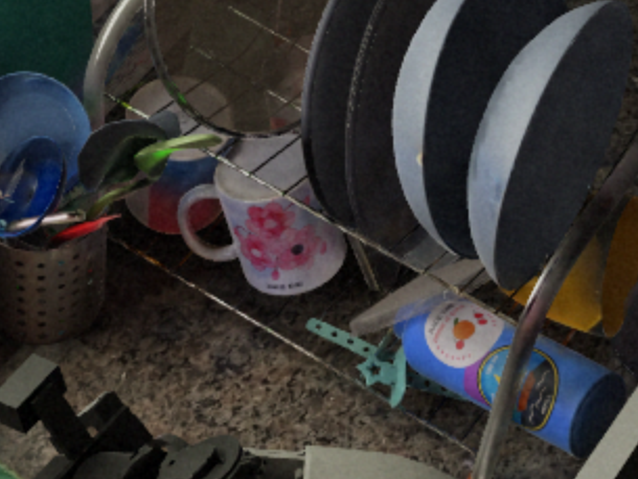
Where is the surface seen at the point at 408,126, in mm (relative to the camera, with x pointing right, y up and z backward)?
(59, 73, -1504)

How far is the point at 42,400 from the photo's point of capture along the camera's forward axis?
4.801 ft

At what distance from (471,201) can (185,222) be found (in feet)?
0.988

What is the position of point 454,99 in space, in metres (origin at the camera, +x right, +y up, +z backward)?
(0.095, 0.098, -1.616)

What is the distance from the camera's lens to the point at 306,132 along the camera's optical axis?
1.545 metres

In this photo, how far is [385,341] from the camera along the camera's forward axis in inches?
68.16

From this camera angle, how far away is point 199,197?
1.725 meters

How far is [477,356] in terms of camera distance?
1637mm

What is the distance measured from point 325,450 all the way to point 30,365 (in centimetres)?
19.8

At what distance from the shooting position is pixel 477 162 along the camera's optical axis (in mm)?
1508

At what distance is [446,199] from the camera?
1.621 m

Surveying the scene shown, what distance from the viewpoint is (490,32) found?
64.35 inches
